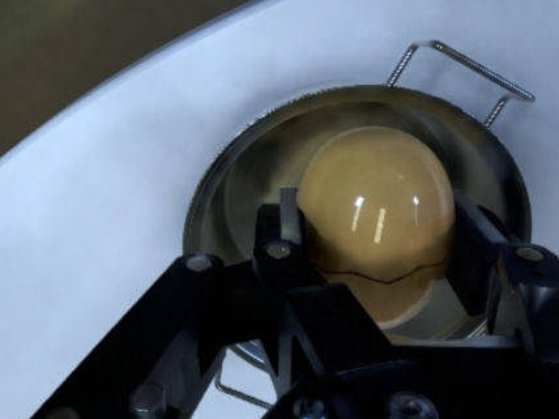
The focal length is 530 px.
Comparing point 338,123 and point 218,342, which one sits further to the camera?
point 338,123

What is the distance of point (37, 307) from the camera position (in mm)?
206

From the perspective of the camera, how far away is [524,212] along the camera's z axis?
0.506 feet

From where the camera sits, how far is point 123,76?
17.0 cm

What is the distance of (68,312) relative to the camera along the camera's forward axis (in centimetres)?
20.8

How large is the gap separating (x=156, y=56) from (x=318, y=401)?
0.404 feet

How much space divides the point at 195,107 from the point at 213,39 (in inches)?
0.91

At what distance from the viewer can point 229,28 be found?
0.164 metres

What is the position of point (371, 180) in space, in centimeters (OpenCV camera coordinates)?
(2.3, -0.7, 13.4)

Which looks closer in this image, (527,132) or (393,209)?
(393,209)

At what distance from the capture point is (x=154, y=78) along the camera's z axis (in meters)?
0.170

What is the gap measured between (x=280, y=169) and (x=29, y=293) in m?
0.109

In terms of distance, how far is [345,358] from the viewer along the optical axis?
8.5 centimetres

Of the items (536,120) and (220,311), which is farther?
(536,120)

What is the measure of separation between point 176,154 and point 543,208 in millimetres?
132

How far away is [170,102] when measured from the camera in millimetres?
174

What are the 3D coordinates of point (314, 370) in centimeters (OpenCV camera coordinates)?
(0.6, 2.7, 9.2)

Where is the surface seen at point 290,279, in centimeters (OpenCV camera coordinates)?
(0.2, 1.5, 11.3)

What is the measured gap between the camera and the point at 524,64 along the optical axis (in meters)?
0.174

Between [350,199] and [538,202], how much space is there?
9.6 cm

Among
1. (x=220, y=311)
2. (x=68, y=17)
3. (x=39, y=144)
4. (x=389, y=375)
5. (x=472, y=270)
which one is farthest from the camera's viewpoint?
(x=68, y=17)

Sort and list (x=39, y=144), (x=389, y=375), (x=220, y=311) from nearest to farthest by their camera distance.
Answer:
(x=389, y=375) < (x=220, y=311) < (x=39, y=144)
